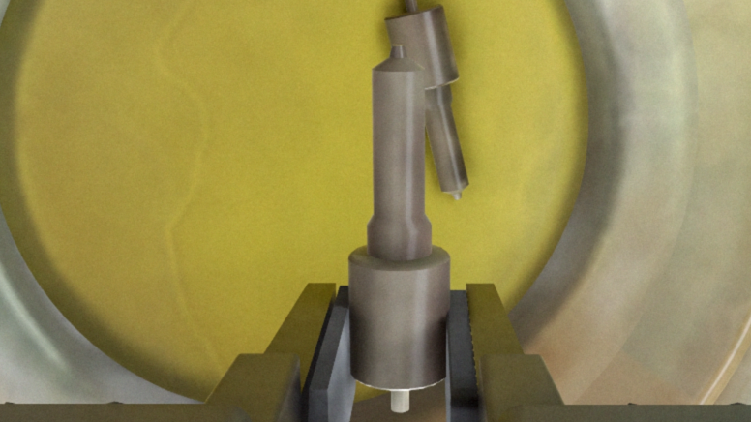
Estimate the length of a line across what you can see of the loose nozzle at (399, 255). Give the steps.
Physical size ≈ 5.0 cm
Edges: (399, 44), (399, 412)
Size in the image = 412 - 44 = 368 px
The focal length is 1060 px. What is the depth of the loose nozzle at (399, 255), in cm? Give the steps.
Depth = focal length · physical size / size in the image = 1060 · 5.0 / 368 = 14.4 cm
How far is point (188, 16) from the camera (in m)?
0.23
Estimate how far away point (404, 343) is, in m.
0.14
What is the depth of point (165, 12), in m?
0.23
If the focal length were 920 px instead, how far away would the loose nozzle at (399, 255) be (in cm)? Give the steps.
Depth = focal length · physical size / size in the image = 920 · 5.0 / 368 = 12.5 cm
